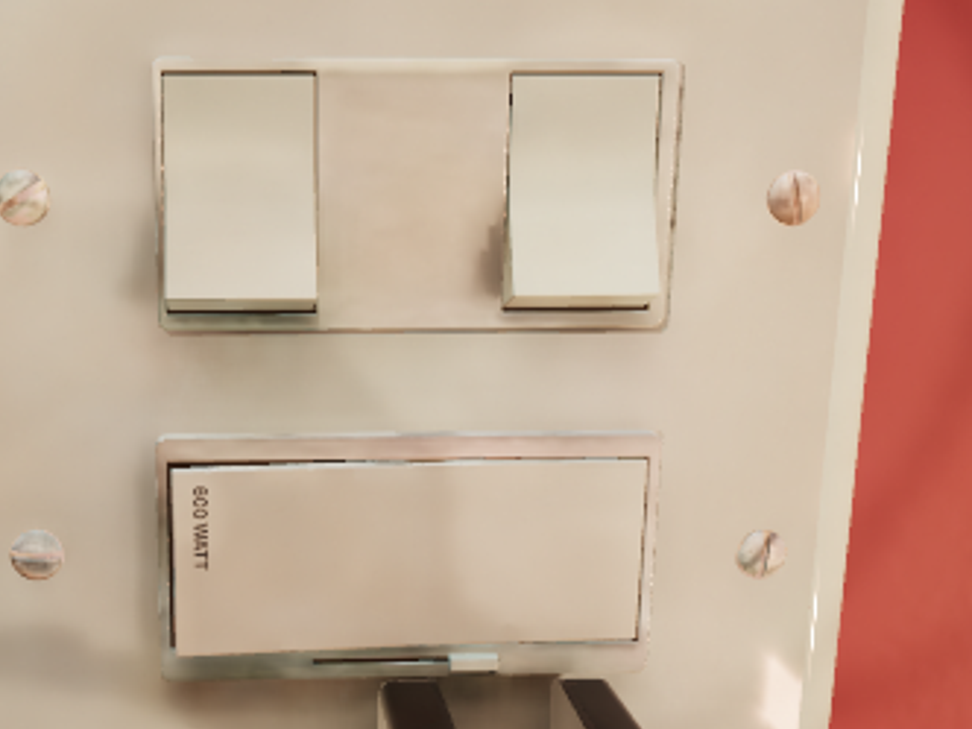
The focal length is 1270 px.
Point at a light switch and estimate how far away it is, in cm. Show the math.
Pixel: (223, 168)
Endpoints: (238, 76), (238, 310)
Size in the image = 310 - 76 = 234 px
Actual size ~ 2.8 cm
Distance = focal length * actual size / size in the image = 1270 * 2.8 / 234 = 15.2 cm
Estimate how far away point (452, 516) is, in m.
0.162
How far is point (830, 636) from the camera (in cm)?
17.4
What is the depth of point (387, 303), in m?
0.158
